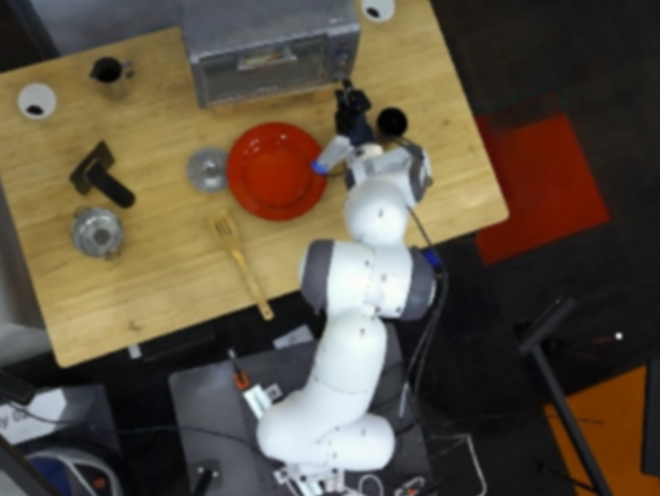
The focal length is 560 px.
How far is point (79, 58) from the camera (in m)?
1.42
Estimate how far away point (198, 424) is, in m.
1.41
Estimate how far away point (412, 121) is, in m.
1.48
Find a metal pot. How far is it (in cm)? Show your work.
Pixel: (108, 232)
Edges: (71, 233), (124, 233)
Apparent span = 124 - 71 = 53 px
Physical span ~ 12.3 cm
Depth = focal length * physical span / apparent span = 560 * 12.3 / 53 = 130.0 cm
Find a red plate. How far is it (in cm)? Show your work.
Pixel: (282, 179)
Edges: (265, 122), (285, 220)
Apparent span = sqrt((285 - 265)**2 + (220 - 122)**2) = 100 px
Physical span ~ 25.5 cm
Depth = focal length * physical span / apparent span = 560 * 25.5 / 100 = 142.8 cm
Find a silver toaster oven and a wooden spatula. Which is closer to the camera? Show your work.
Silver toaster oven: at (295, 12), depth ~ 121.8 cm
Wooden spatula: at (234, 238), depth ~ 139.7 cm
Depths: 121.8 < 139.7
Closer to the camera: silver toaster oven
